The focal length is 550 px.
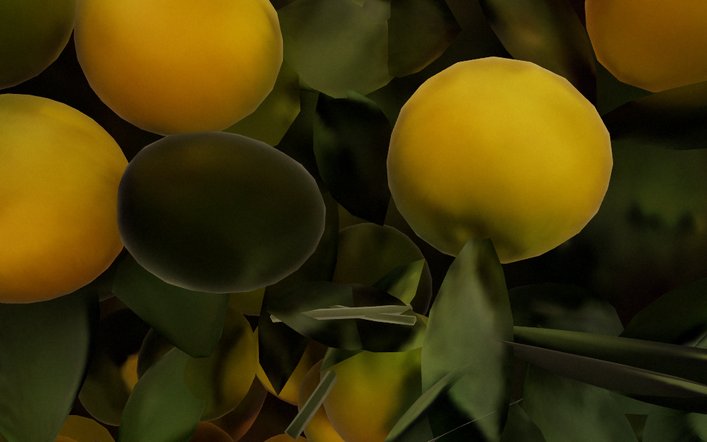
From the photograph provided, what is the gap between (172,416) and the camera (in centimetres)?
22.7

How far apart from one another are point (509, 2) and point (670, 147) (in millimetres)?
62

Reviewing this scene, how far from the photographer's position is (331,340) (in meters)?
0.143

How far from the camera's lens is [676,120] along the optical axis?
0.143 meters

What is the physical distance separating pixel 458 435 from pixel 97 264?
0.342 ft

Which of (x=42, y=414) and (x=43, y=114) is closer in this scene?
(x=43, y=114)

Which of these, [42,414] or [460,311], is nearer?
[460,311]

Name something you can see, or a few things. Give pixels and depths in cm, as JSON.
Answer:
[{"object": "orange", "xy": [552, 144], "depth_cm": 12.8}]

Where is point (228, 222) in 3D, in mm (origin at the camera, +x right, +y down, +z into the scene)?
(-31, 0, 136)

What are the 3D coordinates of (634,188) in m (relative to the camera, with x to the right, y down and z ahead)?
(0.147, -0.017, 0.285)

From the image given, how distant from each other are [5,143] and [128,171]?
2.8 cm

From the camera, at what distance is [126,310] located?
0.273 metres

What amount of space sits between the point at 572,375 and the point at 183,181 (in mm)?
104

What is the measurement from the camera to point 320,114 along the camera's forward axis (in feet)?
0.575

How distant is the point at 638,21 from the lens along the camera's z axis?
127 mm

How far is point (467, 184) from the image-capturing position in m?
0.133

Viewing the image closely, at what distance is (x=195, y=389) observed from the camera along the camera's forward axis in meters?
0.230

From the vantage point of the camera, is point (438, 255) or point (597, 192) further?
point (438, 255)
